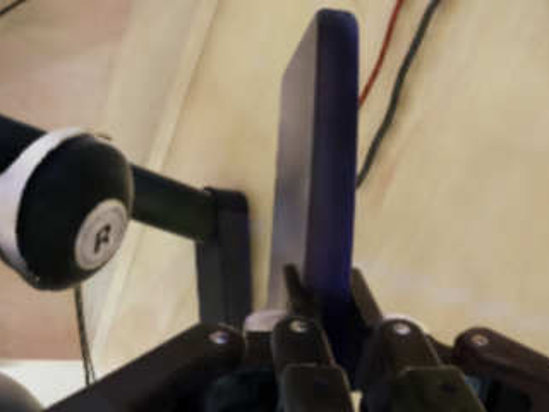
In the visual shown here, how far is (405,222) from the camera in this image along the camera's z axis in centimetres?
30.8

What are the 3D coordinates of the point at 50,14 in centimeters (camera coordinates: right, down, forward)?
(-28.9, -25.2, 66.8)

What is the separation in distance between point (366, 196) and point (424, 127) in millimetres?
58

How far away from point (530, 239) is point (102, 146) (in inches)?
9.34

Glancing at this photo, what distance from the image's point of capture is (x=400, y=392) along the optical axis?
107mm

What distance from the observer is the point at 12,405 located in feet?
1.115

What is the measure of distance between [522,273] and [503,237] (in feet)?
0.066

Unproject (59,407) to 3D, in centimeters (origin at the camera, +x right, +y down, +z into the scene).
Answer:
(-3.6, 3.5, 8.8)

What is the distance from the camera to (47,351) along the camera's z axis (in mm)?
717

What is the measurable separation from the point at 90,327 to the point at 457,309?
591mm

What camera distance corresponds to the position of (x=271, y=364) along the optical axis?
120 millimetres

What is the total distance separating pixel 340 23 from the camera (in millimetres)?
154

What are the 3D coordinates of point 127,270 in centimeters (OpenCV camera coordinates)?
(-17.7, 7.9, 66.8)

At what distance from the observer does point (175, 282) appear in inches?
21.68

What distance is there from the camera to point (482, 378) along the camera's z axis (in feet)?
0.397

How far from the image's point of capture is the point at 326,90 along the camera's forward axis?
15.2 cm

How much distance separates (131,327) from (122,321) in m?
0.032
